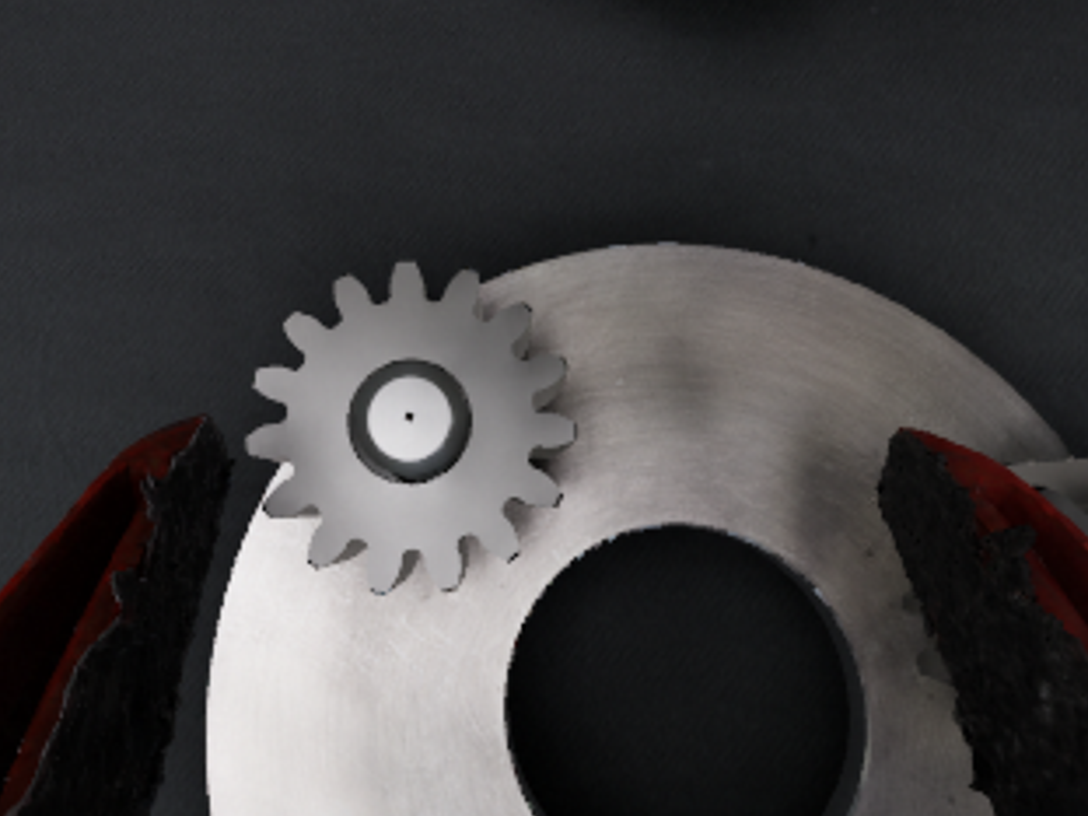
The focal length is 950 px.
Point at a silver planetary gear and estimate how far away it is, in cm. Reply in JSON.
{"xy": [481, 485], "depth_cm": 11.8}
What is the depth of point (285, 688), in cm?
13.7
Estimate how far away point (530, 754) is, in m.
0.141
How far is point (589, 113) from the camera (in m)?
0.164
